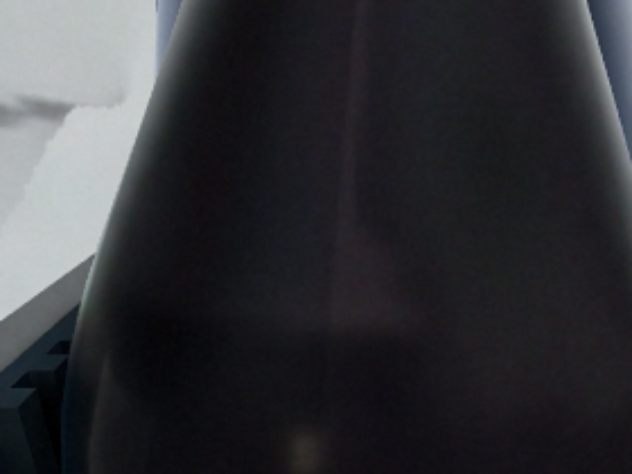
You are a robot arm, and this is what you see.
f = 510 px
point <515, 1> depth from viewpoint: 3.3 cm
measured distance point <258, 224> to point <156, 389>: 1.1 cm
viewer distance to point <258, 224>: 3.2 cm
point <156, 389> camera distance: 3.3 cm
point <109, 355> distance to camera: 3.5 cm
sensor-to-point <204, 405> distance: 3.1 cm
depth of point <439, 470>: 2.8 cm
